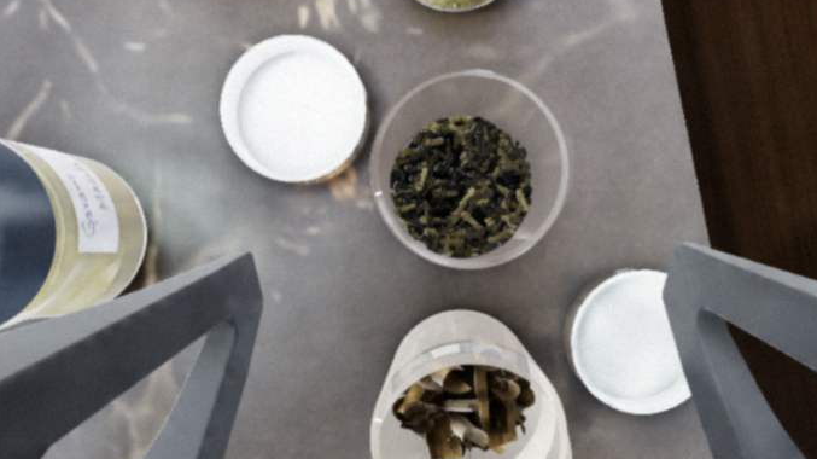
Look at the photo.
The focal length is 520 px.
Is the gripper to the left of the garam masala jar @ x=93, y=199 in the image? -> Nope.
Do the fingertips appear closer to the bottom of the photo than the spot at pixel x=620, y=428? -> Nope.
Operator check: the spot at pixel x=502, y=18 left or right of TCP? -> Right.
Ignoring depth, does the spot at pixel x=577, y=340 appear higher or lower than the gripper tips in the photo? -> Lower.
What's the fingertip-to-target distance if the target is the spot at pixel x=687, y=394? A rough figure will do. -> 22 centimetres.
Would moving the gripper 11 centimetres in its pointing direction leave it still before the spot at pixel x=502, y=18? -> Yep.
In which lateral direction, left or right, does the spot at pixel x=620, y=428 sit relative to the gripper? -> Right.
